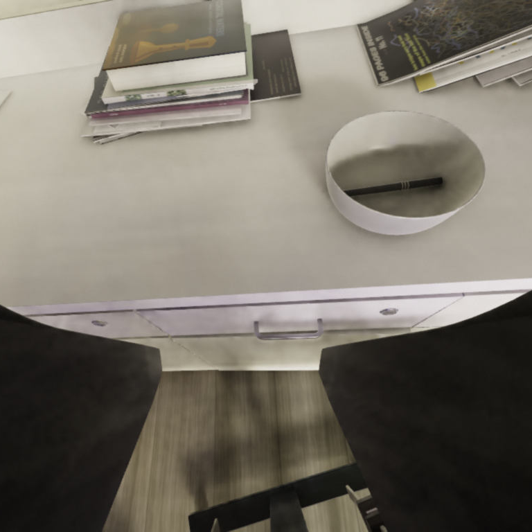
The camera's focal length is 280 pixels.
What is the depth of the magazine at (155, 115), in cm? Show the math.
Actual size ≈ 26.9 cm
Opposite edges: (90, 121), (241, 109)
Size in pixels = √((241 − 90)² + (121 − 109)²) = 151 px
Depth = focal length × actual size / size in pixels = 280 × 26.9 / 151 = 49.9 cm
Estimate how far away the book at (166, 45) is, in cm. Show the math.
Actual size ≈ 23.6 cm
Opposite edges: (107, 53), (245, 36)
Size in pixels = √((245 − 107)² + (53 − 36)²) = 139 px
Depth = focal length × actual size / size in pixels = 280 × 23.6 / 139 = 47.5 cm
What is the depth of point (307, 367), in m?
0.935
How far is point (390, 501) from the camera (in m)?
0.063
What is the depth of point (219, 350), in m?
0.661
